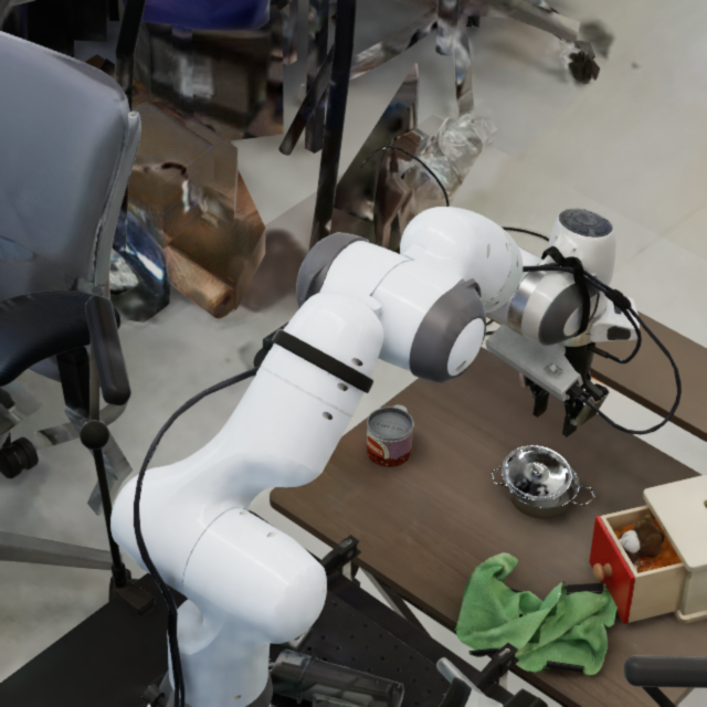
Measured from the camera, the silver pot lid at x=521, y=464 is 2.90 m away.
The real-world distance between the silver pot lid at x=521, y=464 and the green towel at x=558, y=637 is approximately 0.30 m.
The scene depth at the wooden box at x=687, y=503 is 2.74 m.
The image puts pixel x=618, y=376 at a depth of 2.90 m.
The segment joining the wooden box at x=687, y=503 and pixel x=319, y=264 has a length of 0.75 m.
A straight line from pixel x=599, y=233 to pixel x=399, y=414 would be 0.49 m long.
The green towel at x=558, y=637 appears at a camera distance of 2.70 m.
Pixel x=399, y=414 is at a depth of 2.95 m.
